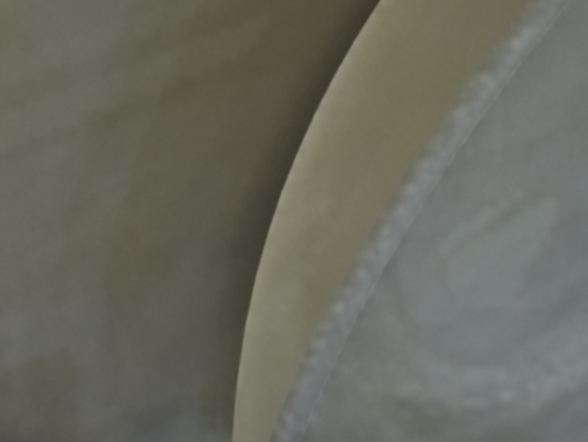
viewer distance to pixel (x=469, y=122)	3.4 inches
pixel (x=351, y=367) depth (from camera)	5.9 inches
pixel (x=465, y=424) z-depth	6.7 inches
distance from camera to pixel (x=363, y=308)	5.8 inches
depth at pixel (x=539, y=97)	5.7 inches
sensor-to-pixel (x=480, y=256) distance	6.1 inches
